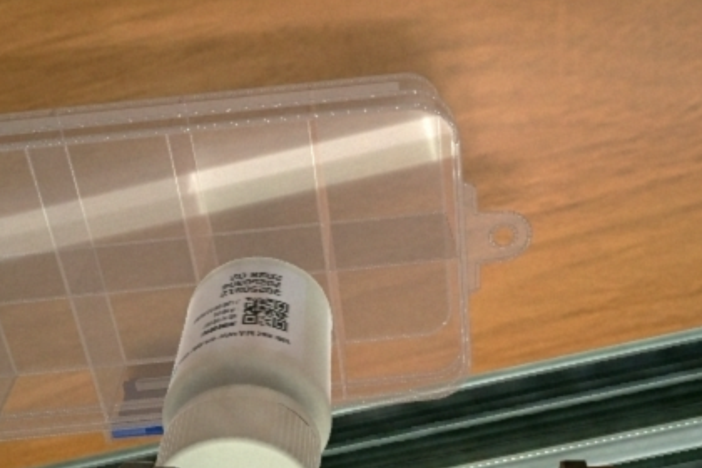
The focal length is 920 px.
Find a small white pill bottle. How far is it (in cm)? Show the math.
Position in the image: (249, 335)
Endpoints: (180, 337), (330, 366)
Size in pixels = √((330 − 180)² + (366 − 337)²) = 153 px
Real size ≈ 2.6 cm
Depth = focal length × real size ÷ size in pixels = 920 × 2.6 ÷ 153 = 15.6 cm
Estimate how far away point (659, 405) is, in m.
0.23
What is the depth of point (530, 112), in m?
0.18
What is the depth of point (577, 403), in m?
0.23
